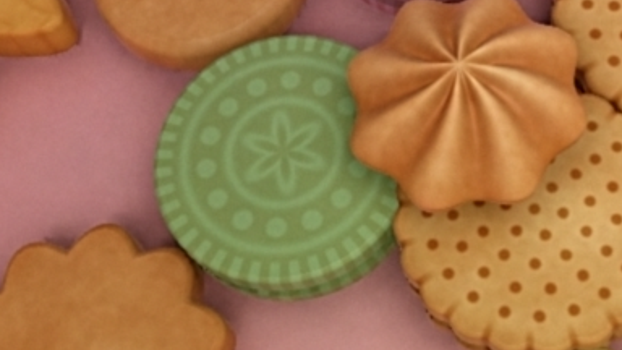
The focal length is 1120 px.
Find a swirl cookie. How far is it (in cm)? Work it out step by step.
Location: (489, 136)
Edges: (357, 112), (574, 89)
Size in pixels = √((574 − 357)² + (112 − 89)²) = 218 px
Physical size ≈ 3.2 cm
Depth = focal length × physical size ÷ size in pixels = 1120 × 3.2 ÷ 218 = 16.4 cm
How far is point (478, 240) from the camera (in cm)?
15.9
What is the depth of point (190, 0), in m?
0.18
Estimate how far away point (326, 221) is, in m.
0.16
